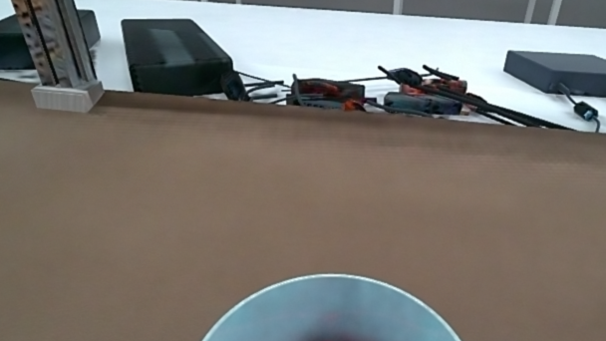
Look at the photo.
**Question:** Say which is nearer to the lens: the small computer @ [570, 74] or the surface at [33, 112]. Return JSON.
**Answer:** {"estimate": "surface at [33, 112]"}

**Question:** Say which is nearer to the lens: the surface at [557, 205] or the surface at [566, 68]. Return JSON.
**Answer:** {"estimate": "surface at [557, 205]"}

**Question:** Say which is nearer to the lens: the surface at [334, 251] or the surface at [407, 299]. Return JSON.
**Answer:** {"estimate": "surface at [407, 299]"}

